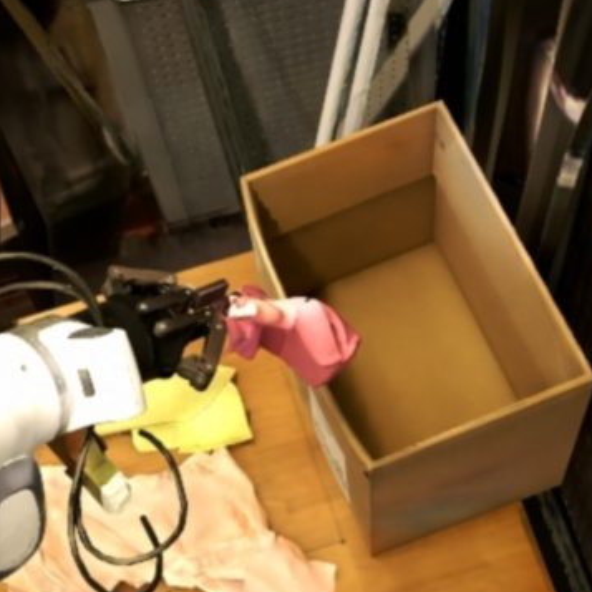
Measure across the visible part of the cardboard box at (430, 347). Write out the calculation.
Physical size ≈ 48.8 cm
Edges: (341, 139), (500, 508)
Size in the image = sqrt((500 - 341)^2 + (508 - 139)^2) = 402 px
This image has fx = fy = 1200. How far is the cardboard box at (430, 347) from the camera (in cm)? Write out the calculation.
Depth = focal length * physical size / size in the image = 1200 * 48.8 / 402 = 145.7 cm
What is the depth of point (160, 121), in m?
2.323
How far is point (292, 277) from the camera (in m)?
1.633
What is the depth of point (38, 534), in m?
0.893
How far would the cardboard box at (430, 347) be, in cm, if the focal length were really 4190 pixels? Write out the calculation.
Depth = focal length * physical size / size in the image = 4190 * 48.8 / 402 = 508.6 cm
